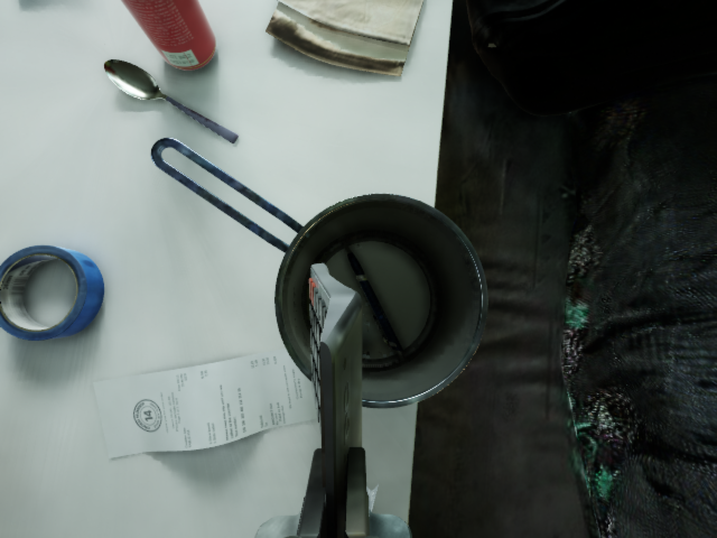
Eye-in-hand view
Q: Estimate how far from the lens the white receipt near (x=178, y=409) is. Report lengths in inches. No need to be exact. Don't use digits.
A: thirteen inches
Q: Estimate how far from the lens the pen near (x=392, y=344) is. Report lengths in inches. No need to be exact. Don't use digits.
A: fourteen inches
Q: Estimate how far from the lens the blue tape near (x=35, y=254) is. Report lengths in inches. No need to be exact. Don't use digits.
A: thirteen inches
